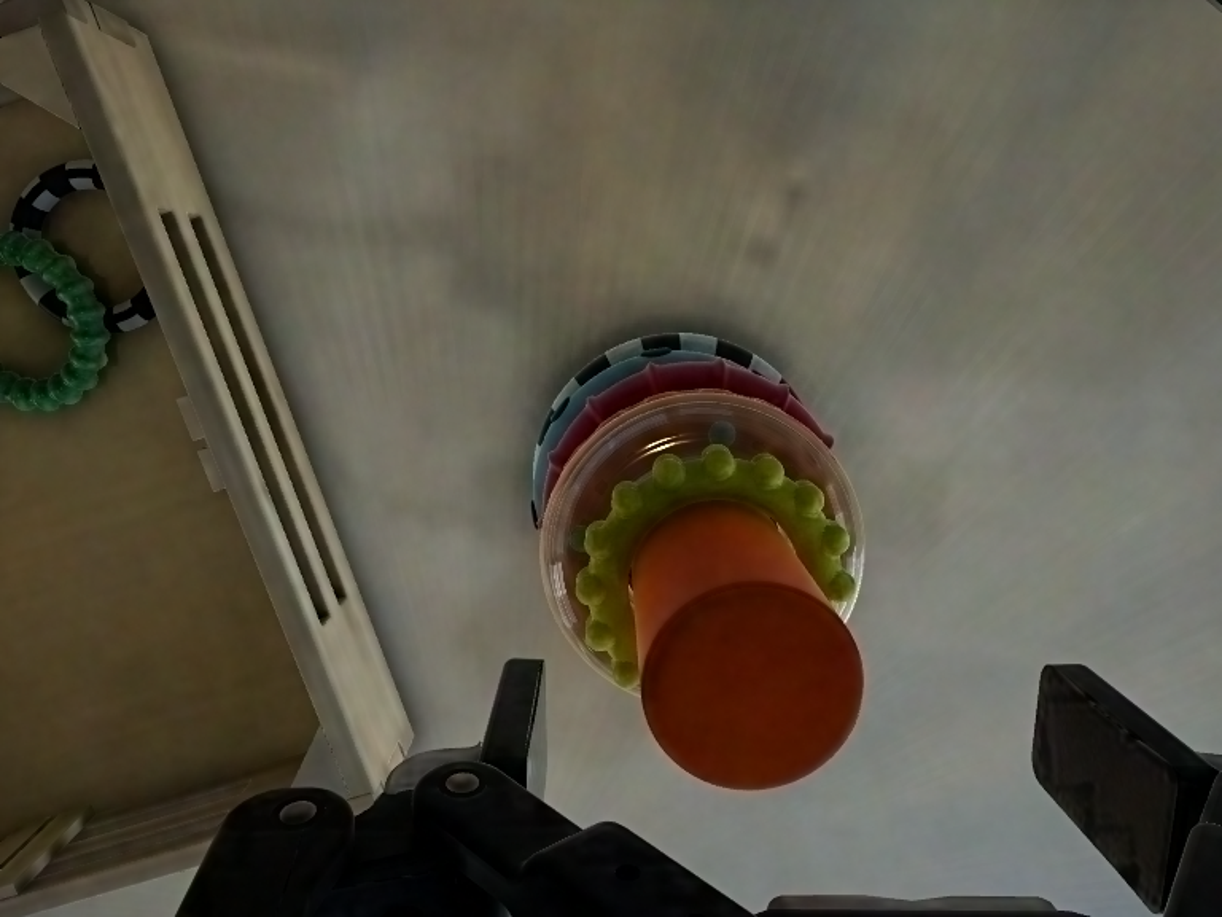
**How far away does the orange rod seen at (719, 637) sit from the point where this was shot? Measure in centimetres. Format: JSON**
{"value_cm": 15.2}

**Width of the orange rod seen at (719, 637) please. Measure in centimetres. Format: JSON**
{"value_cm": 3.8}

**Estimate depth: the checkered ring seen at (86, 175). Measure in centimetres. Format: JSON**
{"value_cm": 31.0}

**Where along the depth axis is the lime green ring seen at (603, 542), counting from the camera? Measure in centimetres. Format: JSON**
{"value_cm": 20.8}

